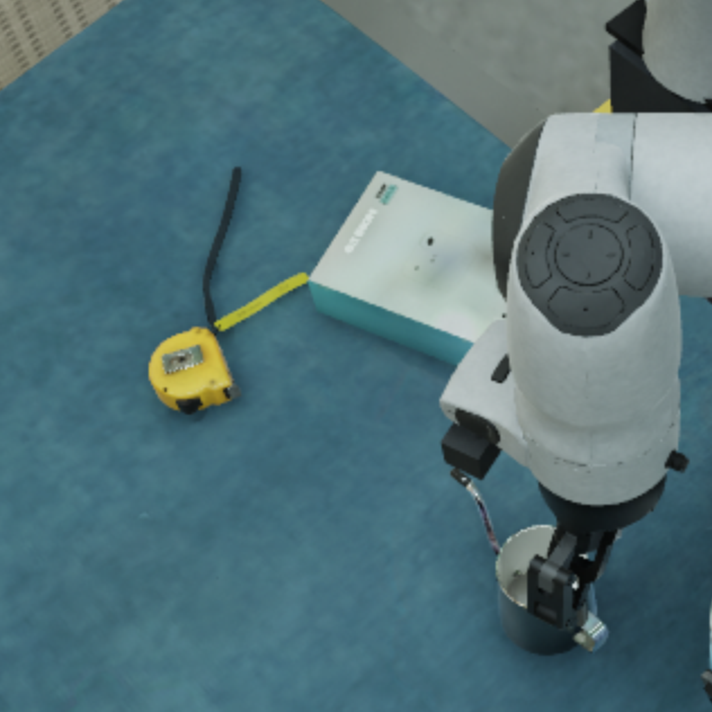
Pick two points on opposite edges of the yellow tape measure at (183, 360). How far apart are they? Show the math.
Physical span: about 6.6 cm
Opposite edges: (171, 335), (205, 407)
Span in pixels = sqrt((205 - 171)^2 + (407 - 335)^2) = 80 px
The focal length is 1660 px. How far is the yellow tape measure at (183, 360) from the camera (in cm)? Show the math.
Distance = focal length * physical span / span in pixels = 1660 * 6.6 / 80 = 136.9 cm
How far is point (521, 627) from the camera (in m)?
1.164
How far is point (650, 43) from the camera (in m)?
1.434
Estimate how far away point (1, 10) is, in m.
1.897
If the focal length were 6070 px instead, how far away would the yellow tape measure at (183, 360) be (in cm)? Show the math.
Distance = focal length * physical span / span in pixels = 6070 * 6.6 / 80 = 500.8 cm
